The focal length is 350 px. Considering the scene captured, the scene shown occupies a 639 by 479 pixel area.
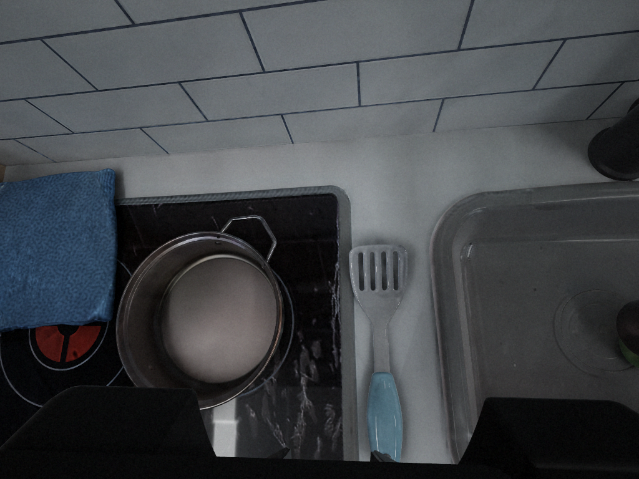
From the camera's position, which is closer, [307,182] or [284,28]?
[284,28]

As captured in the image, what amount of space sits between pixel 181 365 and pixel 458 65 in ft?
0.783

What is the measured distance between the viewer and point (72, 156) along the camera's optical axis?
0.908 ft

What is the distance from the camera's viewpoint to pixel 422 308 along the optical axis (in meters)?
0.215

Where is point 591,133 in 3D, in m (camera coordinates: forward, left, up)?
(0.229, -0.179, 0.070)

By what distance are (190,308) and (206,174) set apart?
0.099 metres

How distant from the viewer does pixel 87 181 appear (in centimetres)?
26.5

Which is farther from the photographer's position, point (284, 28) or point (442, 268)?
point (442, 268)

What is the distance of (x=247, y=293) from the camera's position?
0.228 m

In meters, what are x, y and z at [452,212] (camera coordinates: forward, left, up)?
(0.222, -0.085, 0.017)

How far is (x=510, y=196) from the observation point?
219 millimetres

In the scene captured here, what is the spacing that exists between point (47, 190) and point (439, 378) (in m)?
0.310

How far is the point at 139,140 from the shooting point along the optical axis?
9.97 inches

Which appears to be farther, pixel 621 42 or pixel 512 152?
pixel 512 152

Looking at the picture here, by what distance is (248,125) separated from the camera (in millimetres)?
236

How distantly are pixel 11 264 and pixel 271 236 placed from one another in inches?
8.01

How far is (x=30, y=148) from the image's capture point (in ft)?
0.867

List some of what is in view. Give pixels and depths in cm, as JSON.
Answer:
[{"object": "silver pot", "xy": [207, 343], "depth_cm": 22.3}, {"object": "spatula", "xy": [382, 434], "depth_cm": 19.0}]
